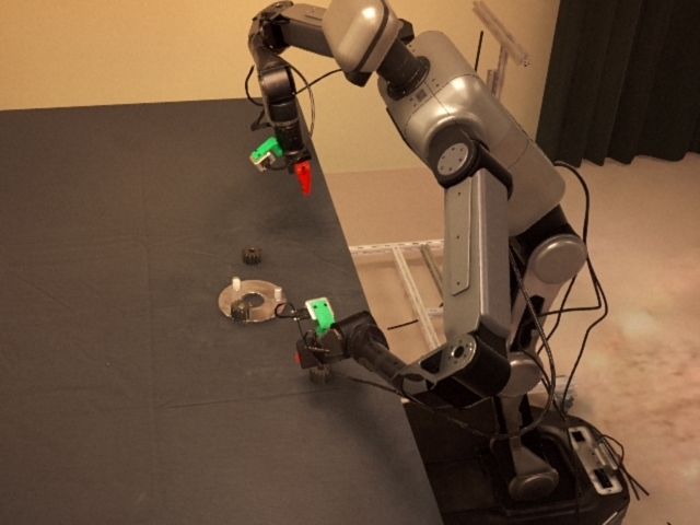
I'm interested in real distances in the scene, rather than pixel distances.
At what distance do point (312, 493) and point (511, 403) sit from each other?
729mm

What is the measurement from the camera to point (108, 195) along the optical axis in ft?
7.389

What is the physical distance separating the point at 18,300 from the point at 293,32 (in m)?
0.811

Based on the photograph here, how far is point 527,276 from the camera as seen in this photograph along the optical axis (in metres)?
1.889

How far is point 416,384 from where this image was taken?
1.319 meters

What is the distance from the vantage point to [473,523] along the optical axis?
2.236 m

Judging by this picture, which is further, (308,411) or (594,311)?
(594,311)

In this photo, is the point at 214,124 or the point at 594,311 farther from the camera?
the point at 594,311

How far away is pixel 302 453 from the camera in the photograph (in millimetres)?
1616

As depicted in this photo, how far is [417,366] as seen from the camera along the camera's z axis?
4.332 ft

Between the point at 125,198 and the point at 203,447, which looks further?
the point at 125,198

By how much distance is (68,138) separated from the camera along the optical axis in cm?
246.6

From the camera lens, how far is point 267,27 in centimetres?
205.8

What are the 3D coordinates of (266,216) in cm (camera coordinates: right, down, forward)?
(-19.5, -10.9, 220.9)

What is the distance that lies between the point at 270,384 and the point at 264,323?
7.01 inches

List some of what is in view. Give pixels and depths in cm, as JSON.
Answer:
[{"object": "carrier plate", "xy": [243, 290], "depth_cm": 196.2}]

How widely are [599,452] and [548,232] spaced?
0.827 metres

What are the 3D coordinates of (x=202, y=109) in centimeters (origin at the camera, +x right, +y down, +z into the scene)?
(-40.9, -42.4, 263.0)
